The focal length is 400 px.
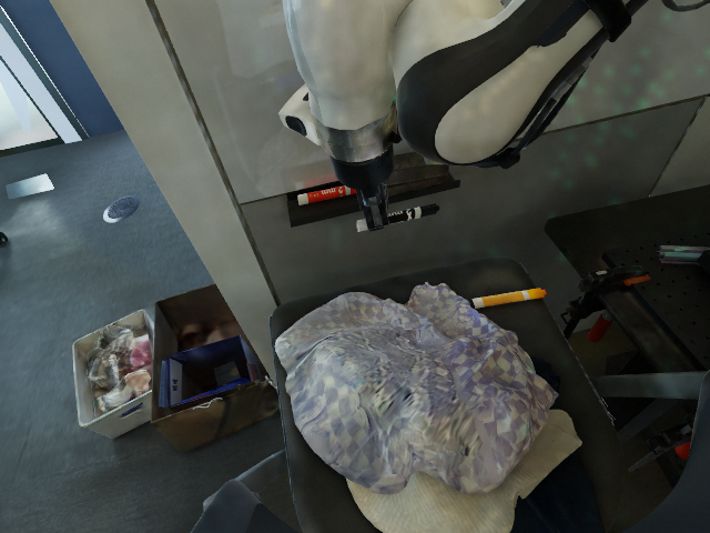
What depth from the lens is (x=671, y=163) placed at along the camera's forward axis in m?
0.919

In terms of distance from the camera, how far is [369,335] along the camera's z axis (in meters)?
0.607

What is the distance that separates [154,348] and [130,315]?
0.313 m

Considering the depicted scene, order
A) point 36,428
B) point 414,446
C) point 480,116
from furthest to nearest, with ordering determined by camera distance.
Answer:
point 36,428
point 414,446
point 480,116

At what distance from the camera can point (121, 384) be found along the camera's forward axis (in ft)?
4.494

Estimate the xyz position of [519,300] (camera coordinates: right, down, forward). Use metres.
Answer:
(0.288, 0.059, 0.694)

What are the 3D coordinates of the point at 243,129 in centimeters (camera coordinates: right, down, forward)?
(-17.5, -21.5, 62.3)

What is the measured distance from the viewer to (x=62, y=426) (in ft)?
4.732

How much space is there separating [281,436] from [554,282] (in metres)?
1.003

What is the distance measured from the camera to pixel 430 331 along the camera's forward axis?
23.99 inches

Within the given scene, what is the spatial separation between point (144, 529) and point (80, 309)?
105.3 centimetres

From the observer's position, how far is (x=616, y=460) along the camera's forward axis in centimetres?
52.9

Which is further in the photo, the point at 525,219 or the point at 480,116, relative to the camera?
the point at 525,219

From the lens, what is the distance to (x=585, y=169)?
865 millimetres

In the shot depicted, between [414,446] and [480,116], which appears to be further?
[414,446]

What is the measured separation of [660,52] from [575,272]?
24.47 inches

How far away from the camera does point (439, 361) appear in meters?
0.547
